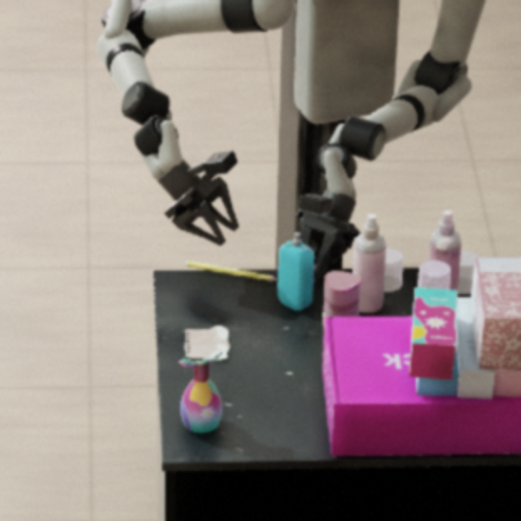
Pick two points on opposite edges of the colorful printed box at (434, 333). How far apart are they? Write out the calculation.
Actual size ≈ 6.4 cm
Opposite edges: (412, 332), (455, 334)
Size in the image = √((455 - 412)² + (334 - 332)²) = 43 px
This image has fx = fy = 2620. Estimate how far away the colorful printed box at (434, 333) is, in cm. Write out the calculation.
Depth = focal length × actual size / size in the image = 2620 × 6.4 / 43 = 390.0 cm
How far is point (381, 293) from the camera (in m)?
4.277
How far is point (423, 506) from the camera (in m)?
4.062
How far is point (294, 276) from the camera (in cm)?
424.3
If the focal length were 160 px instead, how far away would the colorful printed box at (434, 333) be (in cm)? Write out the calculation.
Depth = focal length × actual size / size in the image = 160 × 6.4 / 43 = 23.8 cm
